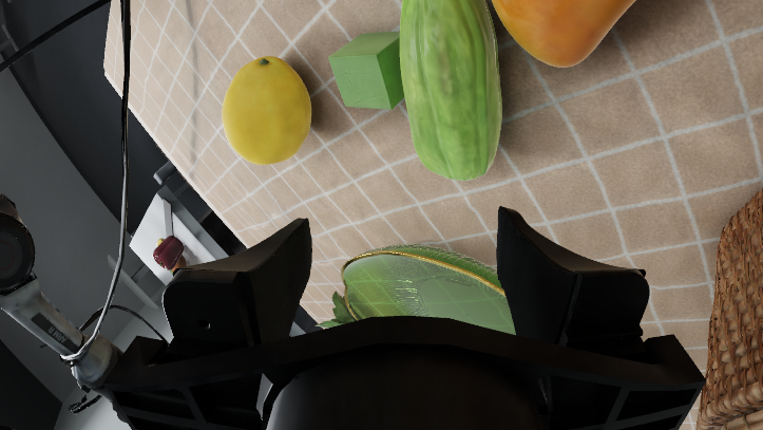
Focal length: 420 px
<question>Along the approach vector, what's the offset from the TCP to the yellow lemon? Give it in cm. Tell me briefly.</question>
<answer>Close to 11.9 centimeters.</answer>
<question>How far is the yellow lemon laterally from where the fingertips are? Give it in cm. Tell me briefly.</question>
<answer>Approximately 9.5 centimeters left.</answer>
<question>Lining up with the light green cucumber — what's the left/right and up/down move for the gripper? Give it in cm. Tell me briefly.</question>
<answer>Approximately 1.8 centimeters right and 7.3 centimeters up.</answer>
<question>Camera view: the point at 515,178 left or right of the gripper? Tell me briefly.</question>
<answer>Confirmed: right.</answer>
<question>From the camera's perspective on the wrist, up or down to point at the yellow lemon? Tell me briefly.</question>
<answer>Go up to aim at the yellow lemon.</answer>
<question>Tell me how far the end effector's fingertips are from the point at 313,11. Give it in cm. Tell me briefly.</question>
<answer>About 17.4 centimeters from the point at 313,11.</answer>
<question>Check whether the point at 8,244 lies right of the TCP.</question>
<answer>Nope</answer>
